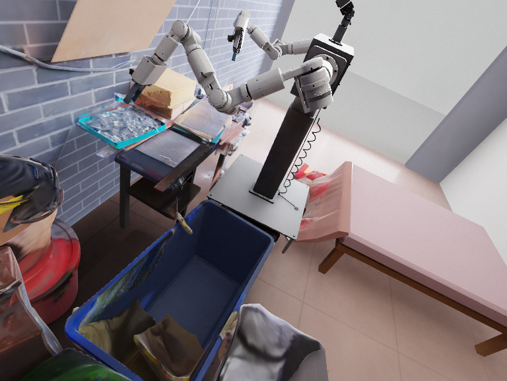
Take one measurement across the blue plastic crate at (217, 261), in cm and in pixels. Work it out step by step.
Actual size ≈ 40.5 cm
Edge pixels: (128, 265), (231, 324)
Size in pixels = sqrt((231 - 128)^2 + (324 - 265)^2) = 119 px
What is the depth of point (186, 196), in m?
1.29
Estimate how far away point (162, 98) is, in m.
1.31
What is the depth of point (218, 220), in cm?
128.8
